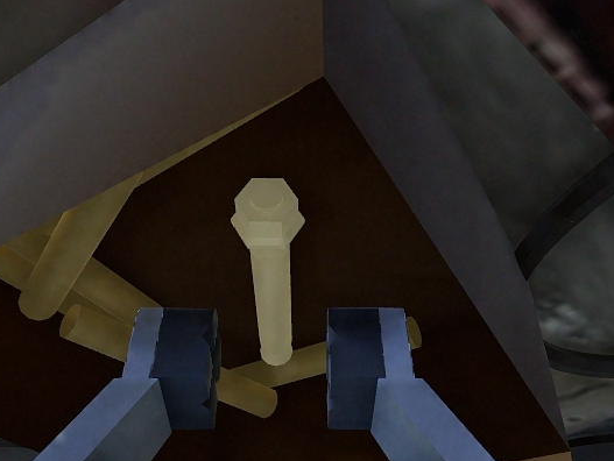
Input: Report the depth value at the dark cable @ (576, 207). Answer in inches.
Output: 5.4 inches.
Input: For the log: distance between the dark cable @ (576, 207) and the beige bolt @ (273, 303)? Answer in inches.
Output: 2.6 inches.
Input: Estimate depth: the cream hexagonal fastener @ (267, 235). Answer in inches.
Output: 4.8 inches.
